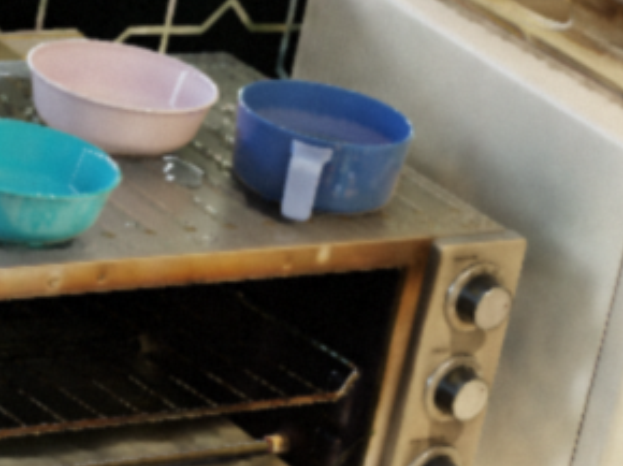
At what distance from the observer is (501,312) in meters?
2.240

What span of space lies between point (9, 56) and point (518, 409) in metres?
0.420

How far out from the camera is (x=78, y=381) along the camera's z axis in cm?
238.6

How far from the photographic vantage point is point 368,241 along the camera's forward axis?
2192 mm

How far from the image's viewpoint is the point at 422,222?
7.350 ft

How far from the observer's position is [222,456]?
229.7 cm

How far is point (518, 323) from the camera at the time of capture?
239.2cm

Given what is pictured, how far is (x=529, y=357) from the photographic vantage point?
238.4 centimetres

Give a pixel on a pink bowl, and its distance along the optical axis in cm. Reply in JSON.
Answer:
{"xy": [140, 104], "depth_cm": 230.4}

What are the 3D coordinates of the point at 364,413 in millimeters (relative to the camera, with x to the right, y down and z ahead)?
(32, 109, 2262)

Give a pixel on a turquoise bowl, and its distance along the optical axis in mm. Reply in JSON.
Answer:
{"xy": [9, 183], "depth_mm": 2135}

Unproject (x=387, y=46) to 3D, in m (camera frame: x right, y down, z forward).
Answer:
(0.051, -0.124, 2.497)

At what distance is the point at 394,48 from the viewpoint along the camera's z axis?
2491mm

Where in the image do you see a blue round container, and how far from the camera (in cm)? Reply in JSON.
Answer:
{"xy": [310, 170], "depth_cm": 217.4}
